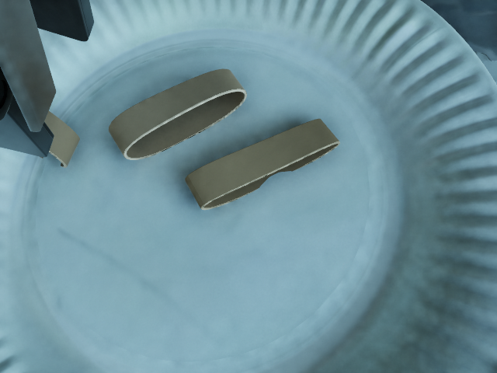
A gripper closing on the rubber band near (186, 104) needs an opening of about 21 mm.
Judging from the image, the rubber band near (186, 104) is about 52 mm long.
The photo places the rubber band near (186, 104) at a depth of 143 mm.
